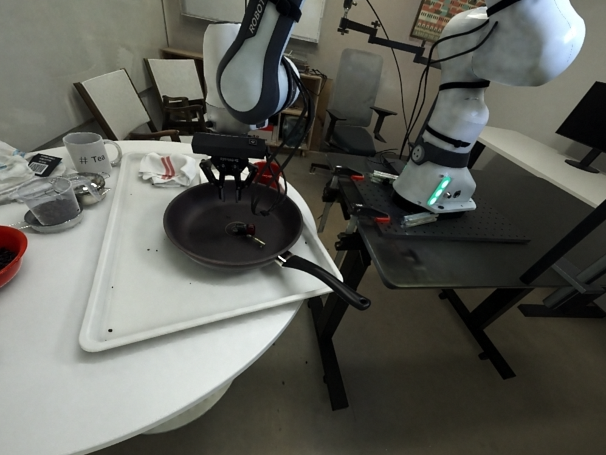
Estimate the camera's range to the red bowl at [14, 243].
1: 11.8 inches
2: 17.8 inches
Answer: 2: 17.8 inches
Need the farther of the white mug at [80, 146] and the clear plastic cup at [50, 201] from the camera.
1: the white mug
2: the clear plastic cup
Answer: 1: the white mug
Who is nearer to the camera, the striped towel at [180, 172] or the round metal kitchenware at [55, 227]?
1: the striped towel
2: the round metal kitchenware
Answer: 2: the round metal kitchenware
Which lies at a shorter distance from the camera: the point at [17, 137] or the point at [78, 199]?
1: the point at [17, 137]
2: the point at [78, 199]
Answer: 2: the point at [78, 199]
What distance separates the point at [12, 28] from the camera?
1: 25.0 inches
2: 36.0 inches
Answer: 2: 36.0 inches
